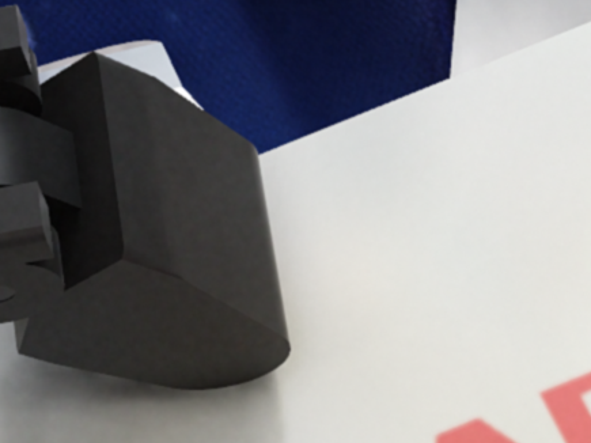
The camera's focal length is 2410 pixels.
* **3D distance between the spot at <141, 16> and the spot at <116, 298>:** 26.8 cm
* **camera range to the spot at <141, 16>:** 64.2 cm
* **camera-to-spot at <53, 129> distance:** 38.2 cm
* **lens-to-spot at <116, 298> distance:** 38.2 cm
